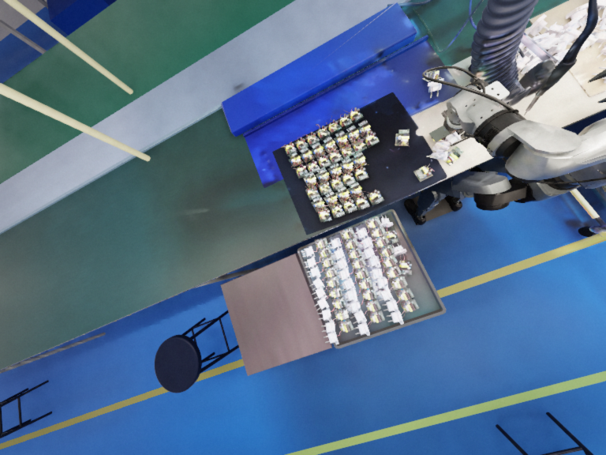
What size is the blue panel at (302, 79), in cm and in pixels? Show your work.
True size: about 79.7 cm
Edge pixels: (228, 122), (408, 19)
Size in the image = sqrt((408 - 228)^2 + (122 - 19)^2) = 207 px
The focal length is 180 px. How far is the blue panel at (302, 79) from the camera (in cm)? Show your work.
Depth = focal length * true size / size in the image = 180 * 79.7 / 207 = 69.3 cm
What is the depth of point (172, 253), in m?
0.785
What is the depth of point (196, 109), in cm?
85.5
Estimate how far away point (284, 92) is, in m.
0.739
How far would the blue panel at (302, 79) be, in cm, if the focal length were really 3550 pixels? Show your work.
Depth = focal length * true size / size in the image = 3550 * 79.7 / 207 = 1366.8 cm
